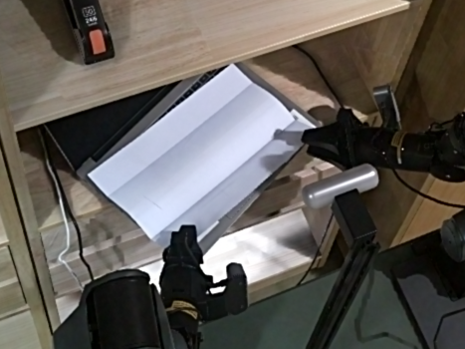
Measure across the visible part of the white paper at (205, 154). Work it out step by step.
Physical size: about 29.4 cm
Endpoints: (130, 215), (276, 98)
Apparent size = sqrt((276 - 130)^2 + (215 - 98)^2) = 187 px
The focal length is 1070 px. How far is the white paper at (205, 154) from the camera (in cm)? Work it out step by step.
Distance from the camera = focal length * physical size / apparent size = 1070 * 29.4 / 187 = 168.2 cm
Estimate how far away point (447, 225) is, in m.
1.517
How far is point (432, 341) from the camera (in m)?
1.570
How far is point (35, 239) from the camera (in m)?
1.596
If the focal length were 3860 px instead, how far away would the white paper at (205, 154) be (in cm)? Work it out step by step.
Distance from the camera = focal length * physical size / apparent size = 3860 * 29.4 / 187 = 606.9 cm
